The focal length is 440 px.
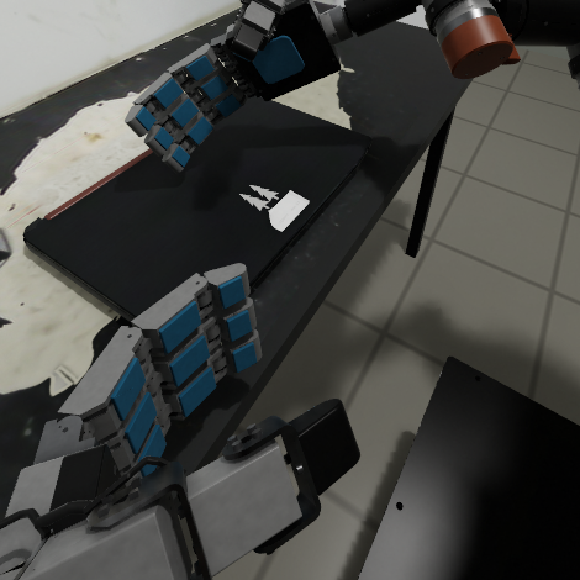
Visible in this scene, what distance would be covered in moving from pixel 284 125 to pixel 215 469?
550mm

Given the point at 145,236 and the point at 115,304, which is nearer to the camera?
the point at 115,304

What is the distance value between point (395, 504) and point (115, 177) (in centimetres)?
61.6

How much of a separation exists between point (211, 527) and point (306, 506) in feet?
0.126

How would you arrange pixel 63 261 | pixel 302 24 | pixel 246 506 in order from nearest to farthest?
pixel 246 506, pixel 302 24, pixel 63 261

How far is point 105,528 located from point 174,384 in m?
0.180

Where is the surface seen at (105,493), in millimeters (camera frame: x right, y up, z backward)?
(-64, -63, -194)

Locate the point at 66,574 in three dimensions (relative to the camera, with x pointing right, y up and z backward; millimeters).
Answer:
(-67, -79, -179)

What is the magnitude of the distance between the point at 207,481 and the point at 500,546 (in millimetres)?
678

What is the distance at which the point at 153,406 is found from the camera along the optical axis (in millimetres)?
340

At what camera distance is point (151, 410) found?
13.27 inches

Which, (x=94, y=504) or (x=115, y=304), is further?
(x=115, y=304)

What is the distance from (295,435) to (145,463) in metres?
0.058

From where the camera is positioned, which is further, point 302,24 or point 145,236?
point 145,236

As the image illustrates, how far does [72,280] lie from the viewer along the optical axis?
0.525m

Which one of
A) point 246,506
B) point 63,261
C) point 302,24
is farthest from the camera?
point 63,261

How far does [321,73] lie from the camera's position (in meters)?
0.502

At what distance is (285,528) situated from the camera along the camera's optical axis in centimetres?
20.0

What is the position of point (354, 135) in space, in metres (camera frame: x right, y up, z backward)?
(0.099, 0.246, -0.623)

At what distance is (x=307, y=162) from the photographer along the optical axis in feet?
1.938

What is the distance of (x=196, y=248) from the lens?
51.4cm

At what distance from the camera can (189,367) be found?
361 mm

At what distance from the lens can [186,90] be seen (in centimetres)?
52.2
